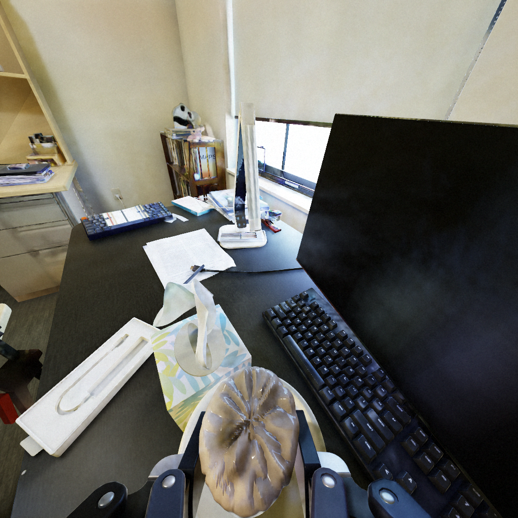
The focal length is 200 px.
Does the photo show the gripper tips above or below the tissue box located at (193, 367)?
below
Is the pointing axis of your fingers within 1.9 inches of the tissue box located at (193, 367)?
no
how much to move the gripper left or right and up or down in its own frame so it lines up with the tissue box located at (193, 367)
3.2 inches to the left / 1.1 inches down
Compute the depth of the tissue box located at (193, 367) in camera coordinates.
about 10.1 inches
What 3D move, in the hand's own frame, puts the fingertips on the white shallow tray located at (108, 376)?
10.7 inches to the left / 3.7 inches down / 9.9 inches forward
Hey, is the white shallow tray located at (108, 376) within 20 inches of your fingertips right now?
yes
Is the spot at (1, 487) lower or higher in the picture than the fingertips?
lower
